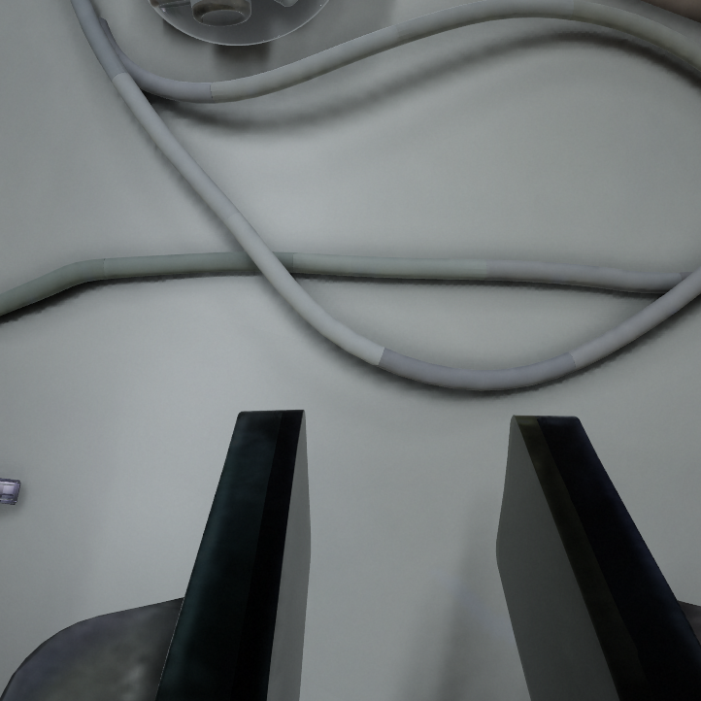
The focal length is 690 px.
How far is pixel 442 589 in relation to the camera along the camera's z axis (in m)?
0.255

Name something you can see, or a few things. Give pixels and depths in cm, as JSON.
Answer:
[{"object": "light grey cable", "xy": [647, 285], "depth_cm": 26.9}]

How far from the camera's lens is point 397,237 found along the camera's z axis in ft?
0.931

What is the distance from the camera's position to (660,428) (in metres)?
0.267

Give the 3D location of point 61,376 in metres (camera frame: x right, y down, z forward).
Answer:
(-0.114, 0.010, 0.273)

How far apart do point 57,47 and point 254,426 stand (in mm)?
295

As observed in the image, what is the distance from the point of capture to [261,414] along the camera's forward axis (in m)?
0.074

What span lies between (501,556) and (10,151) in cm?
28.7

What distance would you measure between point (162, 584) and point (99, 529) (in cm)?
3.2

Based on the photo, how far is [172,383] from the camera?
272mm

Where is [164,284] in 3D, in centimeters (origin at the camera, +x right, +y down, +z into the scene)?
(-7.5, -2.6, 28.0)

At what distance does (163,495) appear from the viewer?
26.3cm

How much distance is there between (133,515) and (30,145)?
161mm

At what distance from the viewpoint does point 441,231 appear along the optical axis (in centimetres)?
28.4

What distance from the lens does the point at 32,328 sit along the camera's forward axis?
27.7 centimetres

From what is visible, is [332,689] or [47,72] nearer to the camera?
[332,689]

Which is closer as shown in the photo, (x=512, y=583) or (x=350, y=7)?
(x=512, y=583)

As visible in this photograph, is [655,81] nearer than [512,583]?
No
